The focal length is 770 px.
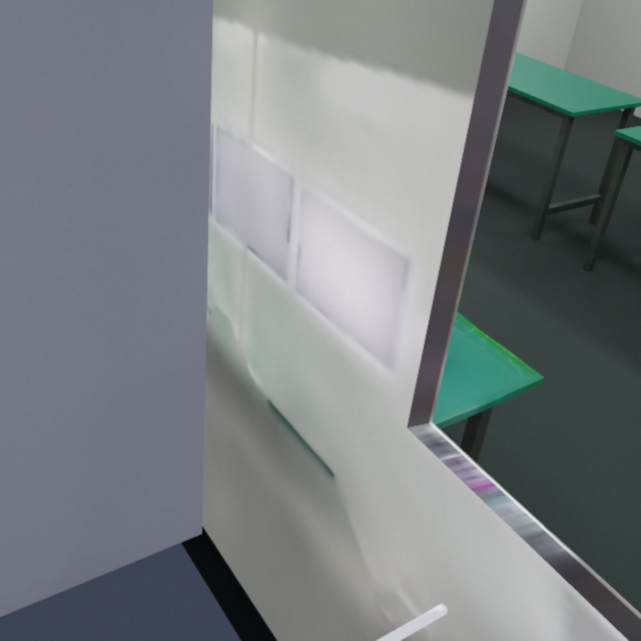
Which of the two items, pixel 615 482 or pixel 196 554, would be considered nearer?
pixel 196 554

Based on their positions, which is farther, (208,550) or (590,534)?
(590,534)

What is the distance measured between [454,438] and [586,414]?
0.594 m

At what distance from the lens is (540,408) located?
303.2cm

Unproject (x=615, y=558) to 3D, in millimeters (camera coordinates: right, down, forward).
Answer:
(932, 751, 2425)

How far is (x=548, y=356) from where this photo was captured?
3.347 metres

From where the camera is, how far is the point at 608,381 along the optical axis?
3233 millimetres

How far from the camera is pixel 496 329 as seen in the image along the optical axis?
11.449 ft

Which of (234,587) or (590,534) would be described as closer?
(234,587)

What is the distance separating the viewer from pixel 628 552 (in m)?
2.451

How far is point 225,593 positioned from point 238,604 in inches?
2.05

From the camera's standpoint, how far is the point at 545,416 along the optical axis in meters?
2.993

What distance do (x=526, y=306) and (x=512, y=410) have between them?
0.829 metres

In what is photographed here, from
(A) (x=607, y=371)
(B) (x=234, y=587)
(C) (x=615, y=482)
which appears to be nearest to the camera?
(B) (x=234, y=587)

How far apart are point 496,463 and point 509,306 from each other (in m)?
1.123

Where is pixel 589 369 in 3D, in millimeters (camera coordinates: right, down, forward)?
(1154, 208, 3294)

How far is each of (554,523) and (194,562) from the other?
1.170 m

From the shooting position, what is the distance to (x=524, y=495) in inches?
103.12

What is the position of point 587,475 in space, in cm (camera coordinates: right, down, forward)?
(95.0, 55.1, 273.4)

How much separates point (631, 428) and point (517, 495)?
0.675 m

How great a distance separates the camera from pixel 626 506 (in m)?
2.623

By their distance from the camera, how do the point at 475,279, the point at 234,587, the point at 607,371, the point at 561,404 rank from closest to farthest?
1. the point at 234,587
2. the point at 561,404
3. the point at 607,371
4. the point at 475,279

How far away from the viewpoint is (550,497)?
2.624 m
